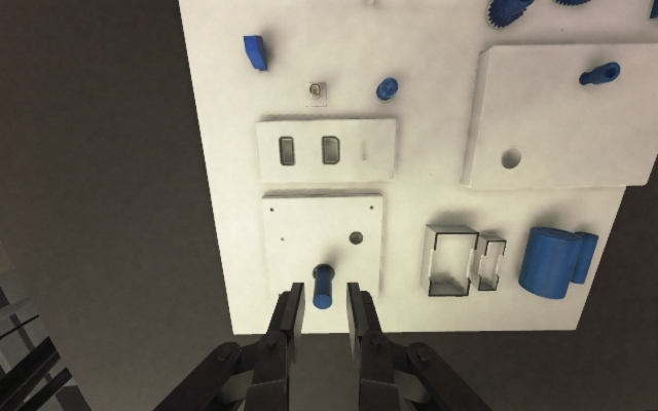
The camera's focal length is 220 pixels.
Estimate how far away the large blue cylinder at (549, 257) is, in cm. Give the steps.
True size ≈ 6.4 cm
Edges: (540, 296), (557, 229)
Size in the image = √((557 − 540)² + (296 − 229)²) = 69 px
Depth = focal length × true size / size in the image = 220 × 6.4 / 69 = 20.4 cm
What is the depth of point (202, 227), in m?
0.217
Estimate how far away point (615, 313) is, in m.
0.244
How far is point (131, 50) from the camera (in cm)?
17.6
